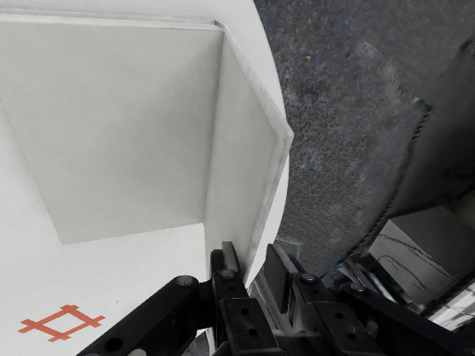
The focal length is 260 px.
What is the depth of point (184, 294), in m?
0.100
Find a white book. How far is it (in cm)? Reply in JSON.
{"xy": [126, 125], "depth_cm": 24.4}
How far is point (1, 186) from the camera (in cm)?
28.5
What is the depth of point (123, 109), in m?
0.235
